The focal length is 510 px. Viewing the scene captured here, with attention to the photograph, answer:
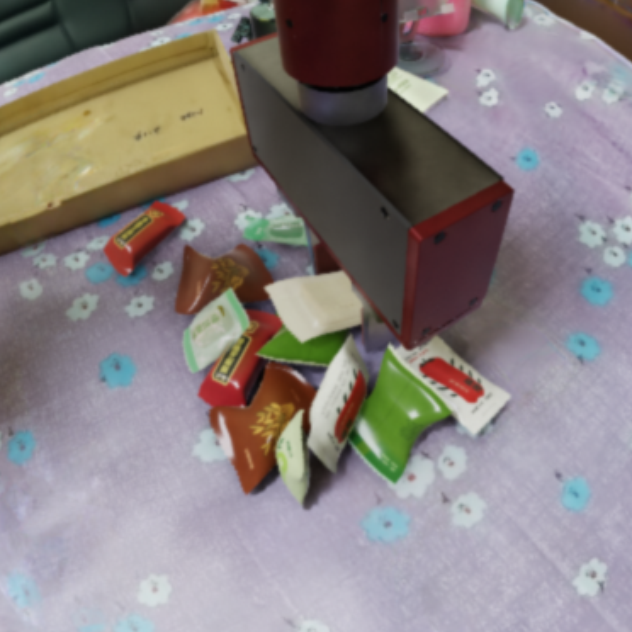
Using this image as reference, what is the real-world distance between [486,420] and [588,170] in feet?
0.816

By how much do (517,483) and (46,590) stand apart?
27.1cm

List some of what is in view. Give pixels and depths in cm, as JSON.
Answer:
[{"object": "pale green cylinder", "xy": [495, 0], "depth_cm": 50.0}, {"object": "green packet", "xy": [389, 437], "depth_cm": 27.2}, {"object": "red candy bar", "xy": [126, 257], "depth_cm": 36.0}, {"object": "brown packet", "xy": [221, 272], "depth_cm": 32.6}, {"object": "brown cardboard tray", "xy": [99, 128], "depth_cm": 46.4}]

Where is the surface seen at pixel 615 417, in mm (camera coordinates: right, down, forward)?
(181, 69, 271)

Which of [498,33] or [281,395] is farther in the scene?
[498,33]

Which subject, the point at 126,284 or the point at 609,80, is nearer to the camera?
the point at 126,284

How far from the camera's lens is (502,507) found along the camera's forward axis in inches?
9.97

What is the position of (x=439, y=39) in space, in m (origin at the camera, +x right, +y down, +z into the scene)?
(0.144, -0.319, 0.517)

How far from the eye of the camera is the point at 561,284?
1.071 ft

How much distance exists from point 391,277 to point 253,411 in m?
0.130

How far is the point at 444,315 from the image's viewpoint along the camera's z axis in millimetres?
204

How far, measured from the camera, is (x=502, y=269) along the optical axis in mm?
339

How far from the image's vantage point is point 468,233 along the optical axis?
165mm

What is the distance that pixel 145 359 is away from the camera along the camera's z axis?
0.326 meters

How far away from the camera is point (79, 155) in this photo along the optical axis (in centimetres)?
44.4

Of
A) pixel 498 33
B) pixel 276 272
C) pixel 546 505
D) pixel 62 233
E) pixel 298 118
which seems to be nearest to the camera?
pixel 298 118

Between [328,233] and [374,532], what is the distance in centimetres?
15.9

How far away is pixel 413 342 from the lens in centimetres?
20.8
